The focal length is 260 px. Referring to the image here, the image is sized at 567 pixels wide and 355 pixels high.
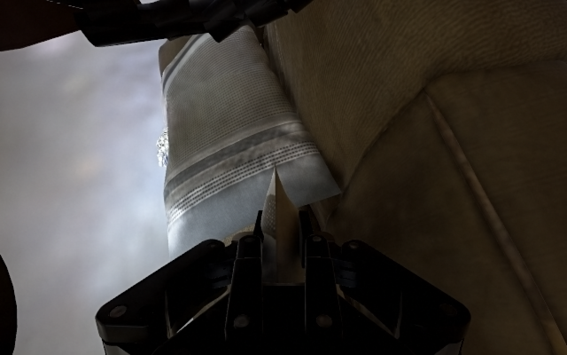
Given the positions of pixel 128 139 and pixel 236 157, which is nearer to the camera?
pixel 236 157

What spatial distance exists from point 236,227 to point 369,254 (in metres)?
0.332

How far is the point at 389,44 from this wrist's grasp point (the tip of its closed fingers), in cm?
16.6

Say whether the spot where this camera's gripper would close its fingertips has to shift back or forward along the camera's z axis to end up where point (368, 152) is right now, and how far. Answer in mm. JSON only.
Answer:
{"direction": "forward", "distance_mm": 102}

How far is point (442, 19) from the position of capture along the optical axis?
7.11 inches

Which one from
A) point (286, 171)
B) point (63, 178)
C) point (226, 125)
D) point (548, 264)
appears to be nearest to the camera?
point (548, 264)

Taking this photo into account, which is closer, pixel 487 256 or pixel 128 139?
pixel 487 256

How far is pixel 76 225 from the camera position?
112.8 centimetres

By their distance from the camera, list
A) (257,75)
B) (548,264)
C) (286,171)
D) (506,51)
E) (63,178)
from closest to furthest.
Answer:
1. (548,264)
2. (506,51)
3. (286,171)
4. (257,75)
5. (63,178)

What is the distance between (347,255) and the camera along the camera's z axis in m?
0.127

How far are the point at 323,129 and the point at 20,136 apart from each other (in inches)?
68.65

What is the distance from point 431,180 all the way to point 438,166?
11mm

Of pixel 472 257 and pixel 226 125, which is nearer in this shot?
pixel 472 257

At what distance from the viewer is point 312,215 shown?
719 millimetres

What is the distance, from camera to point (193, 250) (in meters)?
0.126

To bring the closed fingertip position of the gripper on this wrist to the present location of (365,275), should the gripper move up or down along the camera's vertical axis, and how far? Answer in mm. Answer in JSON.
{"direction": "down", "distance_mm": 19}

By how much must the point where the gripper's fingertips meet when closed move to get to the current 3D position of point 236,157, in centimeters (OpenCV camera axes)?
(-8.1, -6.6, 25.7)

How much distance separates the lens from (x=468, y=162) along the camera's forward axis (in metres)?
0.157

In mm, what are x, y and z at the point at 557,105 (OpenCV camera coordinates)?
(172, -45, 161)

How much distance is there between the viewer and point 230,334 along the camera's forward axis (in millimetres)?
77

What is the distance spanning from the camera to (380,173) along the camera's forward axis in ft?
0.858

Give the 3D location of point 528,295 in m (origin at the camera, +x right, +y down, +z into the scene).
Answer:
(0.123, 0.060, 0.129)

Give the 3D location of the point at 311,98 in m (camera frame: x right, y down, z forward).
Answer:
(0.041, -0.115, 0.376)

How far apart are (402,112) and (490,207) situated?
0.357 ft

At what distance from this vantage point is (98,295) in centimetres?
99.9

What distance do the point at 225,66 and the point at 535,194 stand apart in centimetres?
53.9

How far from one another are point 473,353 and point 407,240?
0.272 feet
